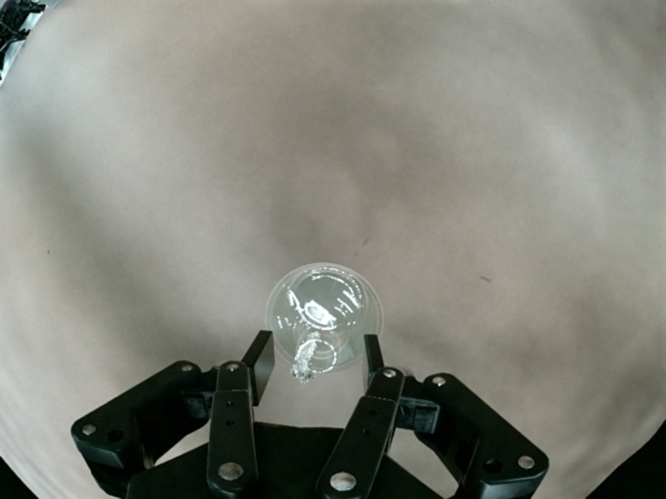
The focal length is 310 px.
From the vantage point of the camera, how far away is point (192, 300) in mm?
248

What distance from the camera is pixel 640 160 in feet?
0.681

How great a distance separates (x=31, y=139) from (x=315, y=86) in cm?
35.3

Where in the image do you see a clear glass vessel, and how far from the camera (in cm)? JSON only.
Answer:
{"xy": [310, 312], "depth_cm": 17.7}

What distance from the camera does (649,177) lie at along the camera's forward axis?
0.686 feet

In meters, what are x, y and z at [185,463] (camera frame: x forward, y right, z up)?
(0.061, -0.039, -0.056)

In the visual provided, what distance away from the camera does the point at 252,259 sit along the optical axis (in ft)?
0.787

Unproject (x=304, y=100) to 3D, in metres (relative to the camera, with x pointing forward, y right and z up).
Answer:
(0.219, -0.022, 0.116)

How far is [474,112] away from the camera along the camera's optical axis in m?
0.214

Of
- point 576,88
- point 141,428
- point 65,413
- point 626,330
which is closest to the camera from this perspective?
point 141,428

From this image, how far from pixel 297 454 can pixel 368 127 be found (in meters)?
0.214

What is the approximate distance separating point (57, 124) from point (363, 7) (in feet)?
1.114

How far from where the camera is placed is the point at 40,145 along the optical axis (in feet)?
0.755

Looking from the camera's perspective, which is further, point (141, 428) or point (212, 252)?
point (212, 252)

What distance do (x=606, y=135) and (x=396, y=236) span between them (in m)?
0.249

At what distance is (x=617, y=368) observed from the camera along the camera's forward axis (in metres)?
0.246

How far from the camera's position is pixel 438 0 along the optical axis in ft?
0.648

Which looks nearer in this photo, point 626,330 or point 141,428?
point 141,428
